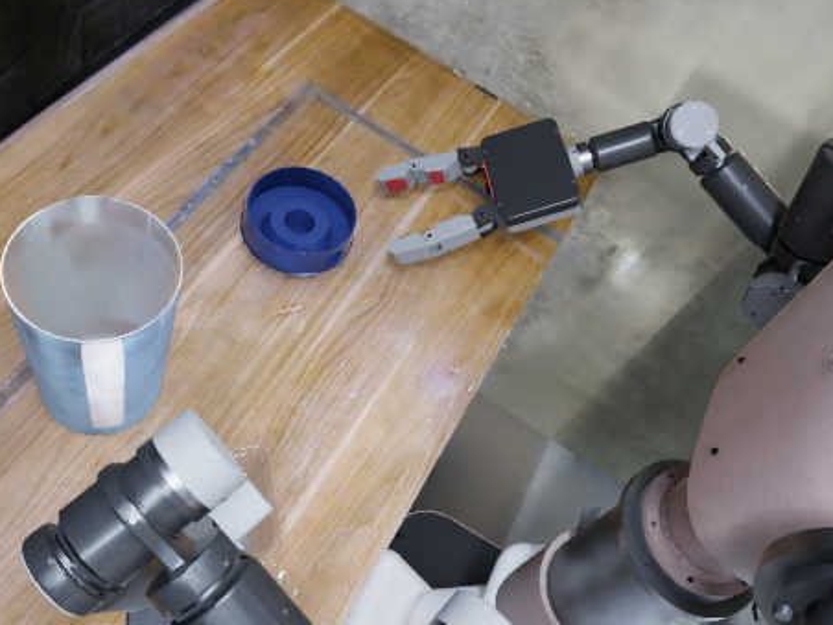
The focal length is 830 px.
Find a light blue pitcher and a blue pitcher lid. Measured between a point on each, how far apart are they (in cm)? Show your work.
Light blue pitcher: at (87, 334), depth ≈ 100.9 cm
Blue pitcher lid: at (310, 205), depth ≈ 118.3 cm
Gap in the image plane ≈ 29.7 cm
Depth gap = 118.3 − 100.9 = 17.4 cm
Straight-line distance = √(gap in the image plane² + depth gap²) = √(29.7² + 17.4²) = 34.4 cm
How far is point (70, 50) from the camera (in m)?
1.22
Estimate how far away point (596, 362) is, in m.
1.84
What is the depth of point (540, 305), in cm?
179.8
